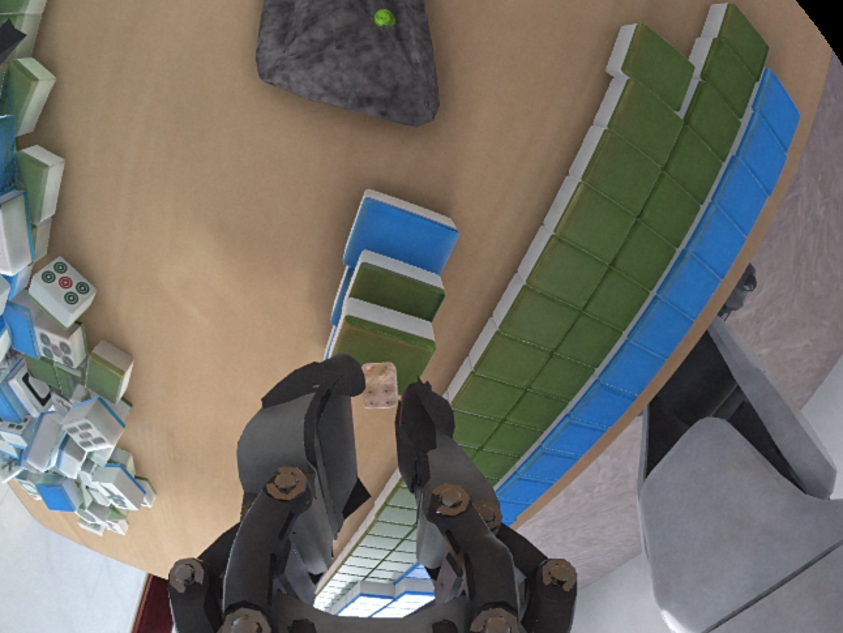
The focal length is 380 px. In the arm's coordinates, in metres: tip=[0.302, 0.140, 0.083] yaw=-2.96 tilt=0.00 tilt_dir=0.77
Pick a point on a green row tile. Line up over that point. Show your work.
Green row tile: pixel (610, 300)
Going straight down, the gripper lands at: (379, 367)
Offset right in the picture ≈ 0.121 m
Offset up in the picture ≈ 0.007 m
Picture right, in the arm's axes = (cos(yaw), sin(yaw)) = (cos(-2.96), sin(-2.96)) = (-0.984, -0.181)
Picture up, in the arm's axes = (-sin(yaw), cos(yaw)) = (0.181, -0.984)
Move = offset right * picture right + offset up * picture up = 0.121 * (-0.984, -0.181) + 0.007 * (0.181, -0.984) = (-0.118, -0.029) m
Target = tip + move = (0.302, 0.140) + (-0.118, -0.029) = (0.184, 0.111) m
Distance to move = sqrt((-0.118)^2 + (-0.029)^2) = 0.122 m
Already lined up (within 0.02 m)? 0.122 >= 0.02, so no
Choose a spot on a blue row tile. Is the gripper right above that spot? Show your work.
Blue row tile: pixel (680, 286)
Going straight down, the gripper lands at: (379, 367)
Offset right in the picture ≈ 0.166 m
Offset up in the picture ≈ 0.020 m
Picture right, in the arm's axes = (cos(yaw), sin(yaw)) = (cos(-2.96), sin(-2.96)) = (-0.984, -0.181)
Picture up, in the arm's axes = (-sin(yaw), cos(yaw)) = (0.181, -0.984)
Move = offset right * picture right + offset up * picture up = 0.166 * (-0.984, -0.181) + 0.020 * (0.181, -0.984) = (-0.160, -0.050) m
Target = tip + move = (0.302, 0.140) + (-0.160, -0.050) = (0.142, 0.090) m
Distance to move = sqrt((-0.160)^2 + (-0.050)^2) = 0.168 m
Lined up (within 0.02 m)? 0.168 >= 0.02, so no
